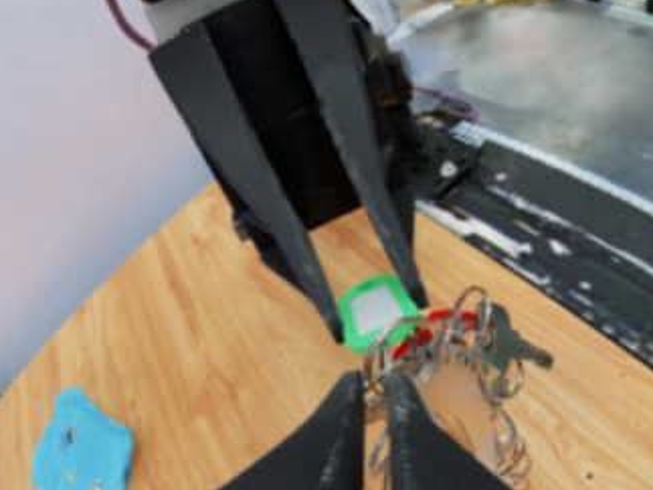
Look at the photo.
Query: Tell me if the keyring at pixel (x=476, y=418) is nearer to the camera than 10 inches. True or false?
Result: true
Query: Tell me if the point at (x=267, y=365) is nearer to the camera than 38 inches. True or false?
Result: true
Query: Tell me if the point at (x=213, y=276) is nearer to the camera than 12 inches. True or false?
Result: false
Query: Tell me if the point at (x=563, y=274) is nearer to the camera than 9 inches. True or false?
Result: false
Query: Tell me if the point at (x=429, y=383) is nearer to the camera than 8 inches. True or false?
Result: true
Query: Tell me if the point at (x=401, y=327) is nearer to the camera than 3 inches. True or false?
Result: false
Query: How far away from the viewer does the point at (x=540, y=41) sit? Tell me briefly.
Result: The depth is 21.4 inches.
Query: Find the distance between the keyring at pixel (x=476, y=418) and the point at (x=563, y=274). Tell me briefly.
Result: Around 8.6 inches.
